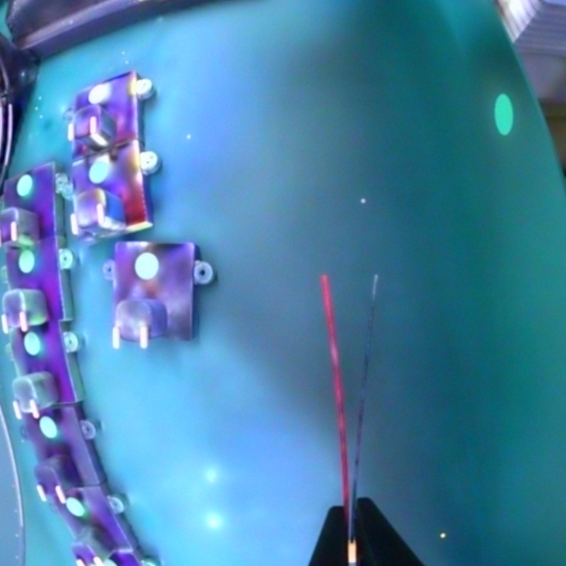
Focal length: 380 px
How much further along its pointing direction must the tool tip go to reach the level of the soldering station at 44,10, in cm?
8.7 centimeters
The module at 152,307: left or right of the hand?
left
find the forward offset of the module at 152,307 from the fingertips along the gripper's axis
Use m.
0.050 meters
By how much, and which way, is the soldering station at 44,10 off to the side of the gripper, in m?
0.155 meters to the left
